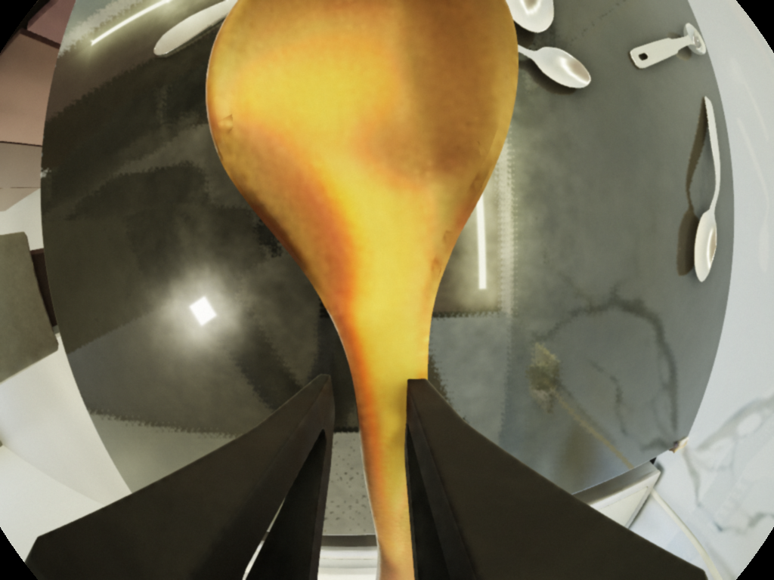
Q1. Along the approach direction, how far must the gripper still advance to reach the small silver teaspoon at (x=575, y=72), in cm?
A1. Only counting the approach direction, the small silver teaspoon at (x=575, y=72) is forward of the fingertip plane by 9.5cm.

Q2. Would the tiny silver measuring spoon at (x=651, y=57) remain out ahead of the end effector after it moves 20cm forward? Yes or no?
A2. no

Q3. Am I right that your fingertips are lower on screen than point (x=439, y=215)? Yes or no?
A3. Yes.

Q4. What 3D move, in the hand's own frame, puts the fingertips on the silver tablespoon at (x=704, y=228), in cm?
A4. Measured from the fingertips in the gripper's own frame, the silver tablespoon at (x=704, y=228) lies 24.0cm right, 4.2cm up and 8.5cm forward.

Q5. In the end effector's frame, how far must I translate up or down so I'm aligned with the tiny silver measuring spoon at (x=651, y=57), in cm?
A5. The up/down offset of the tiny silver measuring spoon at (x=651, y=57) from the tool axis, in the tool frame, is 15.7cm up.

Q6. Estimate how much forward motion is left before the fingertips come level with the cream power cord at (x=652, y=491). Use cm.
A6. Along where the gripper points, the separation between its tips and the cream power cord at (x=652, y=491) is 3.9cm.

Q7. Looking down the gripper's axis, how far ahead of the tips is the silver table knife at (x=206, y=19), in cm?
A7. Looking down the gripper's axis, the fingertips are behind the silver table knife at (x=206, y=19) by 9.7cm.

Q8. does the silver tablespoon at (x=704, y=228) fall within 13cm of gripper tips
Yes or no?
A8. no

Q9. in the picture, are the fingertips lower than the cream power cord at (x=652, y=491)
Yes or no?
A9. No.

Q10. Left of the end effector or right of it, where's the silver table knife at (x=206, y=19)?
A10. To reach the silver table knife at (x=206, y=19), the hand has to go left.

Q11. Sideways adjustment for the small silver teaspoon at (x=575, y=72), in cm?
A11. Relative to the jaws, the side-to-side position of the small silver teaspoon at (x=575, y=72) is 10.9cm right.

